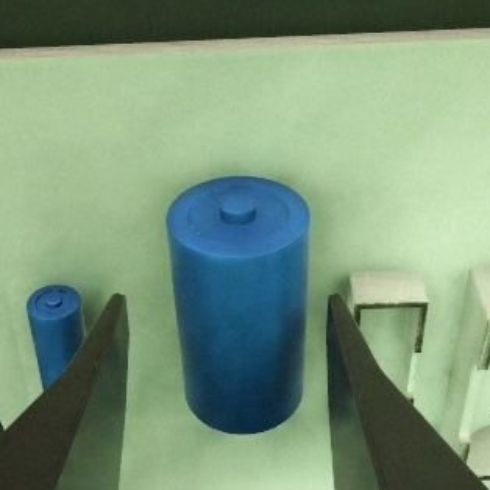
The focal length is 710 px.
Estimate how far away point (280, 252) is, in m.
0.149
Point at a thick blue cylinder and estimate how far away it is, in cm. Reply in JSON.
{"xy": [222, 340], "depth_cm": 16.2}
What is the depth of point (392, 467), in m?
0.118
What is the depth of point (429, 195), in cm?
17.5
